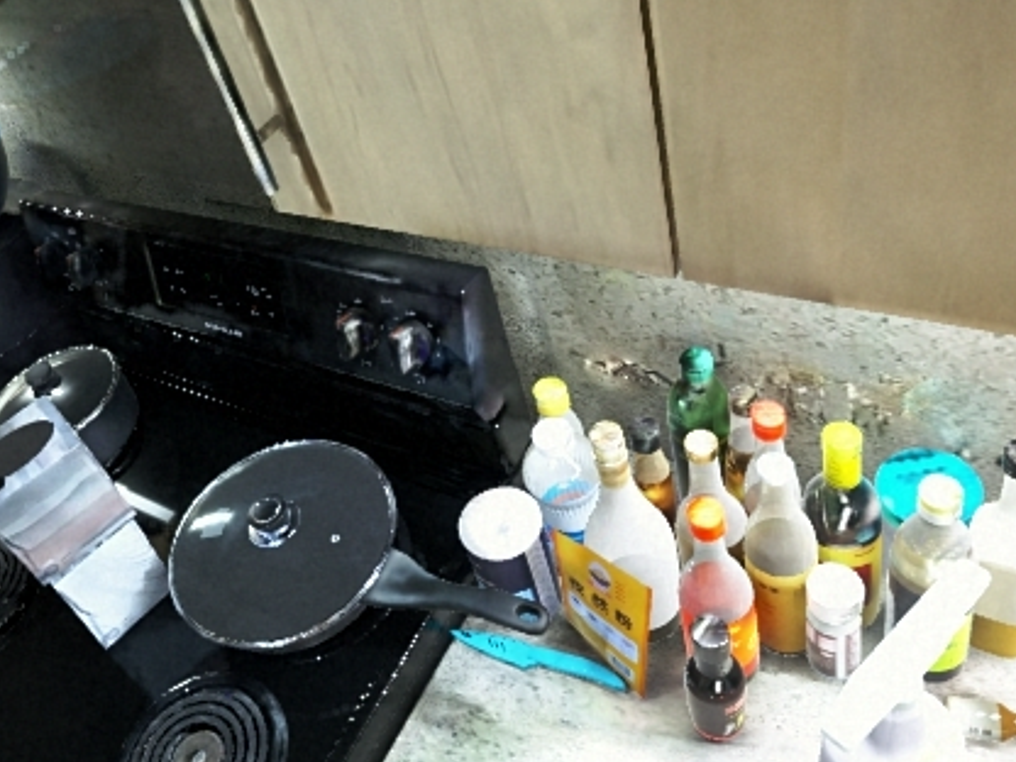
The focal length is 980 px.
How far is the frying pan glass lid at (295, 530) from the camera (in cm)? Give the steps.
Actual span: about 26.3 cm
Edges: (195, 631), (368, 458)
Apparent span = sqrt((368 - 195)^2 + (631 - 458)^2) = 245 px
Depth = focal length * actual span / apparent span = 980 * 26.3 / 245 = 105.2 cm
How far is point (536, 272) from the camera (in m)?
1.071
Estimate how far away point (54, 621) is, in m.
1.181
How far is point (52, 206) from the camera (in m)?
1.373
